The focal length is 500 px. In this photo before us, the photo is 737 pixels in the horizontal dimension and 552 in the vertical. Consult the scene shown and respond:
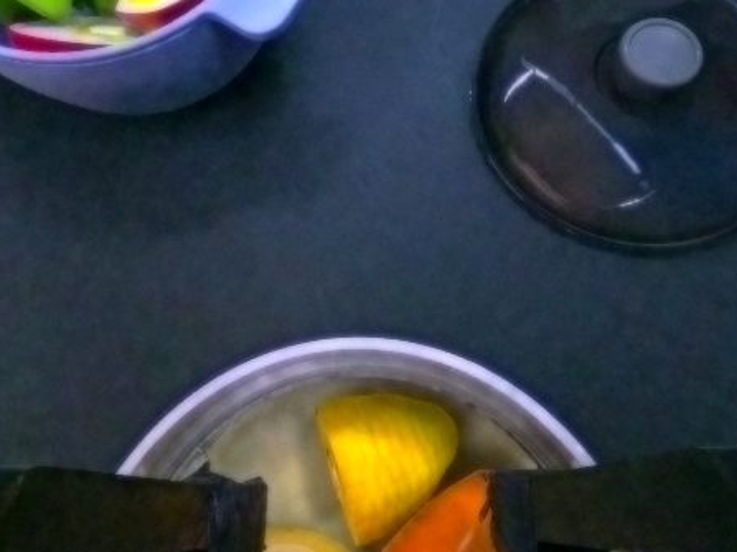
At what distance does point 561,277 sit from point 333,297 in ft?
0.260

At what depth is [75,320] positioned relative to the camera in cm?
18.0

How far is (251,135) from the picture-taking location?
0.191 m

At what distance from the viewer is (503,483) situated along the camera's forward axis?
9.7cm

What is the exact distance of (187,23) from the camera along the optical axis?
0.140 m

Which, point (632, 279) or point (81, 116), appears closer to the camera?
point (632, 279)

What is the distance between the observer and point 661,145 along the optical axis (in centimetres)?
16.6

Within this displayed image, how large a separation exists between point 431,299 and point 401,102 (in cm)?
7.8

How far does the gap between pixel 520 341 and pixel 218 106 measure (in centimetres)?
14.4

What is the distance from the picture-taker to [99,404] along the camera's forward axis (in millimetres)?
173

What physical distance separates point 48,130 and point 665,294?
0.237 metres

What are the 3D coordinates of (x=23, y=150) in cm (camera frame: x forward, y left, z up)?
(19.5, 13.3, 5.1)

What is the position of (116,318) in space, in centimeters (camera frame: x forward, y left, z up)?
(17.9, 8.7, -1.3)

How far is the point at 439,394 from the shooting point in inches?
6.27

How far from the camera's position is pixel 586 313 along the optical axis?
0.169m
